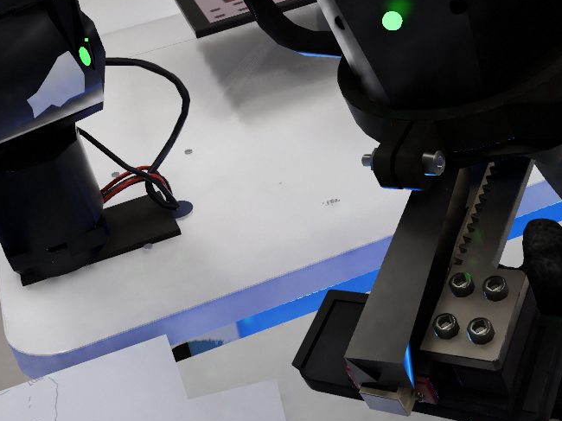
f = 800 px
Between the spot at [397, 331] and the spot at [52, 33], the one lying at greater depth is the spot at [52, 33].
Between the spot at [381, 208] and the spot at [493, 361], the one lying at greater depth is the spot at [381, 208].
From where the picture was taken, the spot at [187, 417] is about 0.33 m away.
The spot at [13, 115] has a depth from the camera of 0.35 m.
